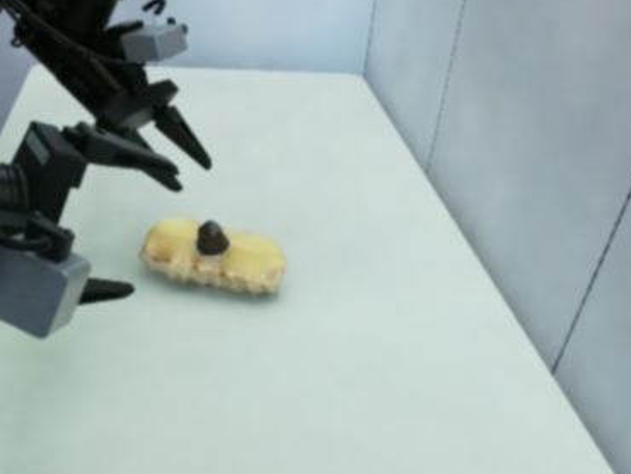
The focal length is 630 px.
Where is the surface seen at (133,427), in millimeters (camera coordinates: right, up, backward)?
(-149, -157, -527)

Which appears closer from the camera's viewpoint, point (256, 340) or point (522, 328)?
point (256, 340)

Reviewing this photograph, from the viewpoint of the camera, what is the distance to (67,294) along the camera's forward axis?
0.322 m

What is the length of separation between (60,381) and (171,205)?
299 mm

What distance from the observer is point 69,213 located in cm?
77.1

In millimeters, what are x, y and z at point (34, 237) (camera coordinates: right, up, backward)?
(-137, -1, -316)

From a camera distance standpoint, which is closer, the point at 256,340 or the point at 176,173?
the point at 176,173

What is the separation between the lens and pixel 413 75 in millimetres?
989

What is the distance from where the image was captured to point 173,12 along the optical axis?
1.144m

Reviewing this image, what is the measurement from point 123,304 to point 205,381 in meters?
0.135

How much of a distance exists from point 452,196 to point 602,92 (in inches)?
12.86

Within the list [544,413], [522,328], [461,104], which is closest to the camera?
[544,413]

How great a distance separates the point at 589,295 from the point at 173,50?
432 mm

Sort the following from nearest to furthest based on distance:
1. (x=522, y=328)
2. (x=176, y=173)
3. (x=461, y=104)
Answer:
(x=176, y=173) < (x=522, y=328) < (x=461, y=104)

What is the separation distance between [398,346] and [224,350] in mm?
172

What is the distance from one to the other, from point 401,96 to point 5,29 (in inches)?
26.96

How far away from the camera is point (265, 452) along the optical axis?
0.517 meters

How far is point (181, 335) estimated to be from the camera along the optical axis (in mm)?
620

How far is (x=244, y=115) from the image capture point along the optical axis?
1.051 meters

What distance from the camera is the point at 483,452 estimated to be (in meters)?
0.535

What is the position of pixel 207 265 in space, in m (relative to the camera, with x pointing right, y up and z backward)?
(-0.110, -0.029, -0.652)

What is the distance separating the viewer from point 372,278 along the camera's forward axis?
2.366 ft

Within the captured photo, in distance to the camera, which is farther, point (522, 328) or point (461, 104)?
point (461, 104)
